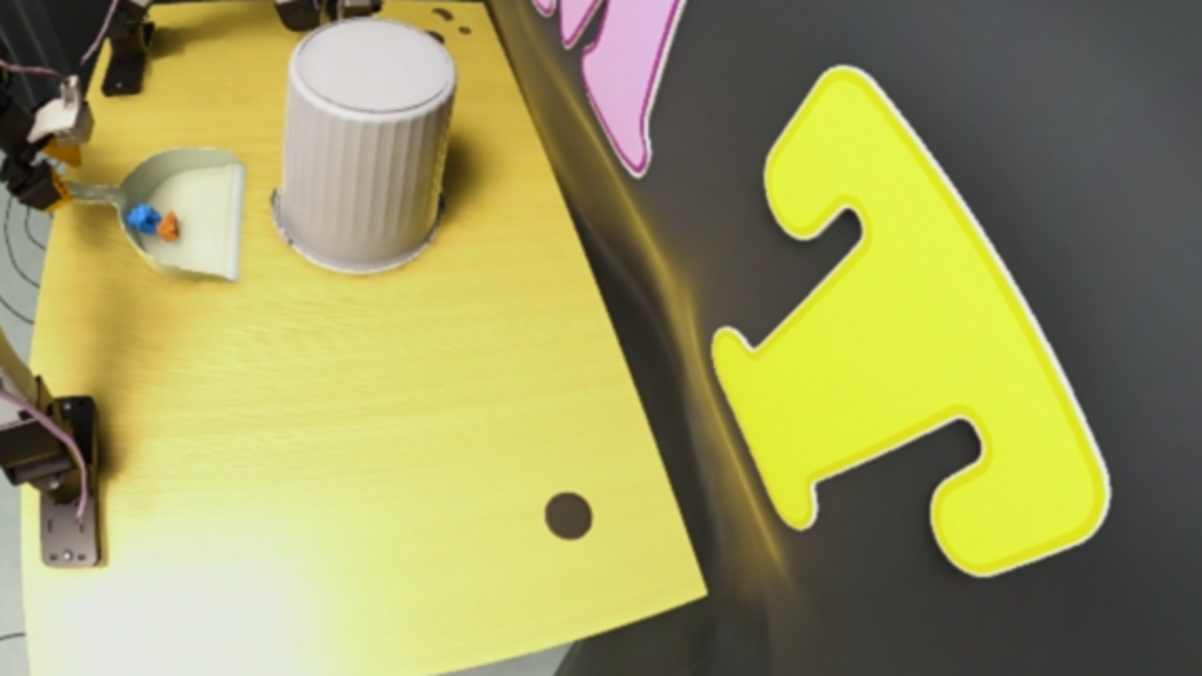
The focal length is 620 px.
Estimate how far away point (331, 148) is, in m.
0.66
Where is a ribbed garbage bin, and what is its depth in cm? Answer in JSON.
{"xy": [348, 106], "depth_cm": 62.3}
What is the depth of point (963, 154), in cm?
22.0
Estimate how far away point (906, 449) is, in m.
0.29
